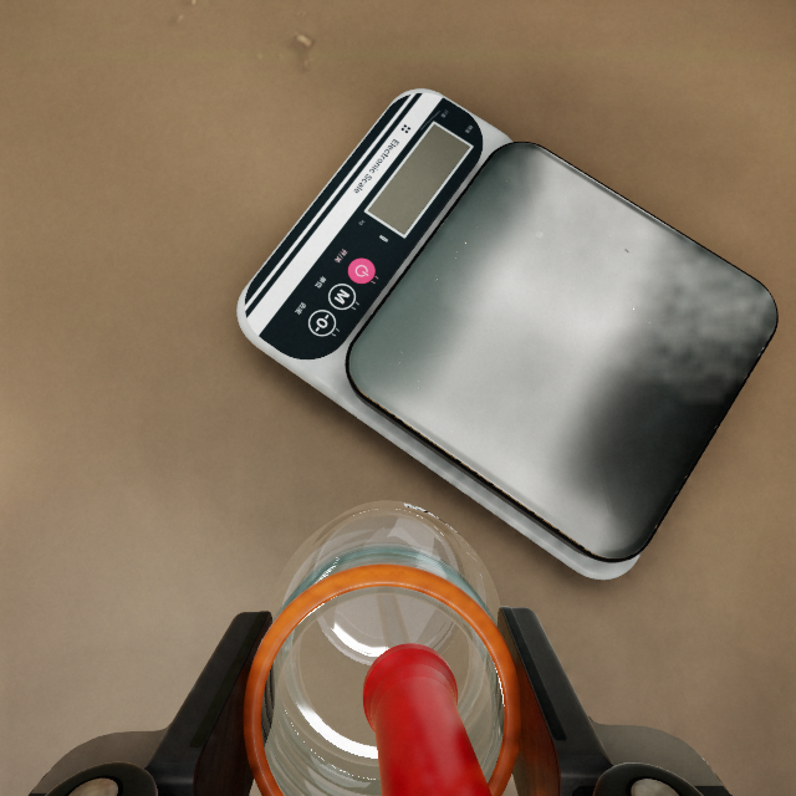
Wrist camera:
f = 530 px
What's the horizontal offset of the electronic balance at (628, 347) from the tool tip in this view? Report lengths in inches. Right by 4 inches
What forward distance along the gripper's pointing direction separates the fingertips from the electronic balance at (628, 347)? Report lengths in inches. 5 inches
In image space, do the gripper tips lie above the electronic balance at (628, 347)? No
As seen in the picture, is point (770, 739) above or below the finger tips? Below
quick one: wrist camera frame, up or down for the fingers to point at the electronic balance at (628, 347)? Up
